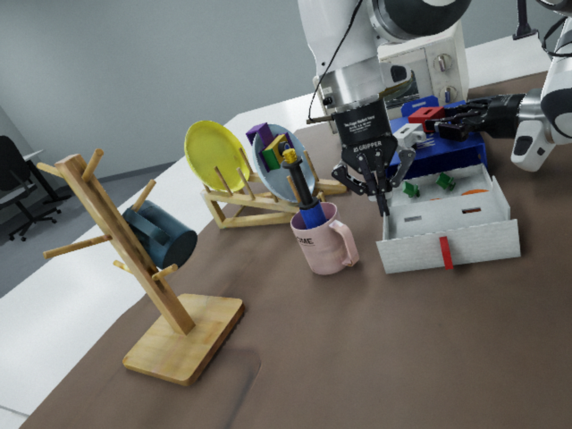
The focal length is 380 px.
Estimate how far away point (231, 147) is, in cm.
94.9
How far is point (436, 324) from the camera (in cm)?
47.3
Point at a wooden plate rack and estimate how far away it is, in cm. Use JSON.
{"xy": [262, 199], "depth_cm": 83.4}
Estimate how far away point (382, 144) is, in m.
0.546
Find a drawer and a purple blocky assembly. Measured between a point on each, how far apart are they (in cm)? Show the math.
Drawer: at (425, 254), depth ≈ 54.5 cm
Purple blocky assembly: at (270, 160), depth ≈ 77.2 cm
Difference in the image plane ≈ 28.8 cm
Depth difference = 77.2 - 54.5 = 22.7 cm
Distance = sqrt(difference in the image plane^2 + depth difference^2) = sqrt(28.8^2 + 22.7^2) = 36.7 cm
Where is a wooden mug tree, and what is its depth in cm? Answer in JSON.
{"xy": [185, 357], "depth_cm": 57.1}
